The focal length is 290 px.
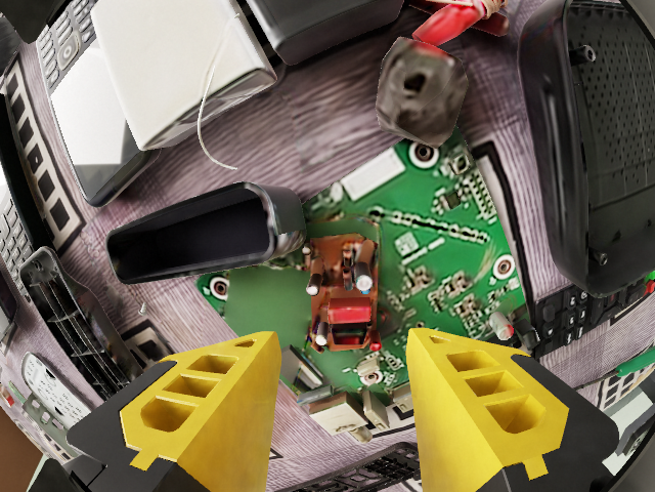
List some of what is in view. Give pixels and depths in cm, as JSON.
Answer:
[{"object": "black small box", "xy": [204, 223], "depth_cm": 11.1}, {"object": "black open remote casing", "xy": [87, 344], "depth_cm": 12.2}, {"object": "green handled screwdriver", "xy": [634, 365], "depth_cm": 12.4}, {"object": "vented rounded casing", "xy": [32, 369], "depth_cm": 16.8}]

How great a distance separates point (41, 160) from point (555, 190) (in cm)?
24.9

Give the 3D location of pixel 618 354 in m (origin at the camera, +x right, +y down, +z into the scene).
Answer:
(0.218, 0.081, 0.131)

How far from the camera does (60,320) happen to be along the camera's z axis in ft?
0.378

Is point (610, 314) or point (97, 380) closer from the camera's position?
point (610, 314)

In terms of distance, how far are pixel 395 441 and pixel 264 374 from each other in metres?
0.134

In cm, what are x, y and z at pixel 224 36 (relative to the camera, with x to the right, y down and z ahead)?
(-2.9, -6.0, 6.5)

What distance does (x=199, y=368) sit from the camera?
6.9 centimetres

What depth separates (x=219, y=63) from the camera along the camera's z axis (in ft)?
0.223

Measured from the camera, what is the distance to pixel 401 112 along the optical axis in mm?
77

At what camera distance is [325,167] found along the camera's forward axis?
104 millimetres

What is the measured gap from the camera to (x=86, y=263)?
4.94 inches

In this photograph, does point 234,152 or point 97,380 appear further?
point 97,380

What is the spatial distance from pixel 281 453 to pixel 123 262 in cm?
16.5

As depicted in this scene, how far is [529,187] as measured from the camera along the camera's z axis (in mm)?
101

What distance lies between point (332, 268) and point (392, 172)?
0.042 metres

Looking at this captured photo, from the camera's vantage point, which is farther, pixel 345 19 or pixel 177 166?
pixel 177 166

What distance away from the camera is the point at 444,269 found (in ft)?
0.363
